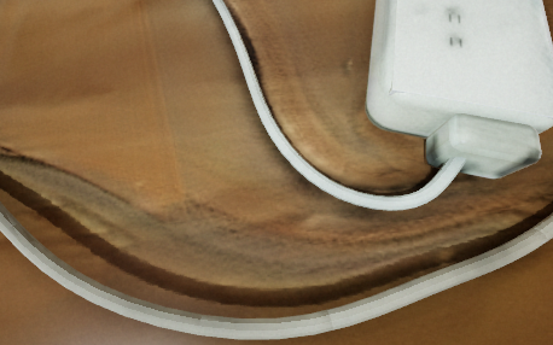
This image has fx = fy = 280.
The camera depth at the white power strip at (478,75) is 0.120 m.
The spot at (432,151) has a depth from the camera of 0.126 m.
The spot at (285,64) has a depth from the camera of 0.153 m.
As far as I can tell, the spot at (364,122) is 0.143 m from the camera.
When the spot at (94,325) and the spot at (153,45) are compared by camera distance, the farther is the spot at (153,45).
distance from the spot at (364,122) to the spot at (263,140) is roughly 0.050 m
